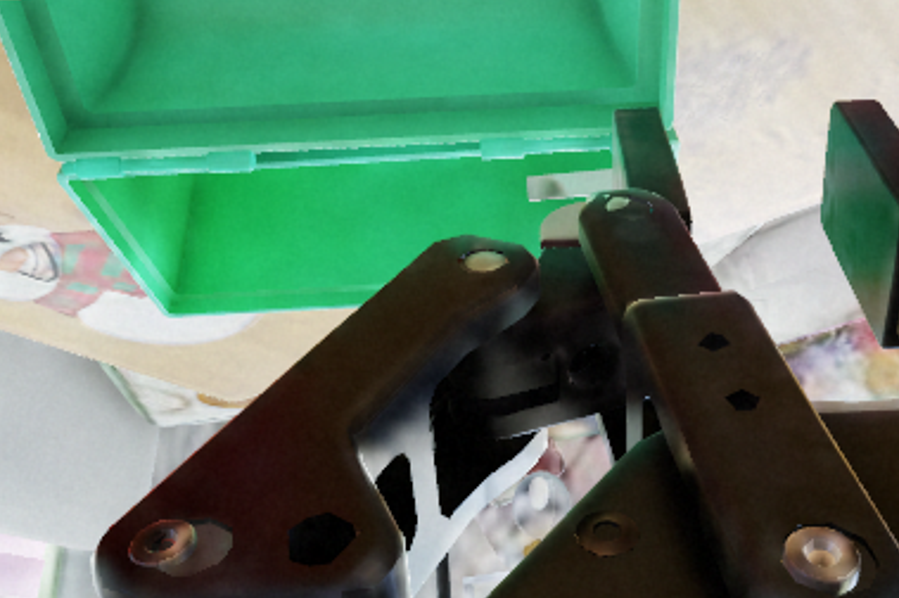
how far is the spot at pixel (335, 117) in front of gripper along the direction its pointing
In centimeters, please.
7.0
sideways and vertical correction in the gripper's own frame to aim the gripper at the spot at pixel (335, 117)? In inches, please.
left by 3.0, down by 0.8
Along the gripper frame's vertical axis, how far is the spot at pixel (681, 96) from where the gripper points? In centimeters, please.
down by 4.9
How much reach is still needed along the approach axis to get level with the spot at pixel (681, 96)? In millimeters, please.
154
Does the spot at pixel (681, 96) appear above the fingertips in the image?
yes
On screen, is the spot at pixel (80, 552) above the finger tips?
no
